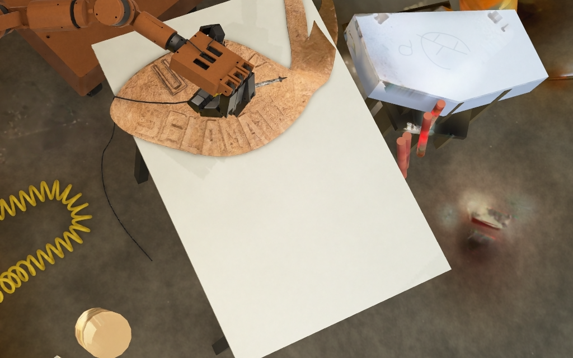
Query: Figure out whether point x=333, y=104 or the yellow coiled air hose at x=32, y=271 is nearer the camera.
a: the yellow coiled air hose at x=32, y=271
b: point x=333, y=104
Result: b: point x=333, y=104
Query: Can you measure point x=540, y=73 to point x=351, y=304?
a: 2.10 m
b: 4.53 m
c: 0.98 m
Result: c: 0.98 m
Query: depth check: the white rectangular block at x=475, y=61 beyond point x=351, y=304?
a: No
b: Yes
Result: b: Yes
Query: which one is more distant point x=540, y=73 or point x=297, y=150
a: point x=540, y=73
b: point x=297, y=150
Result: a: point x=540, y=73
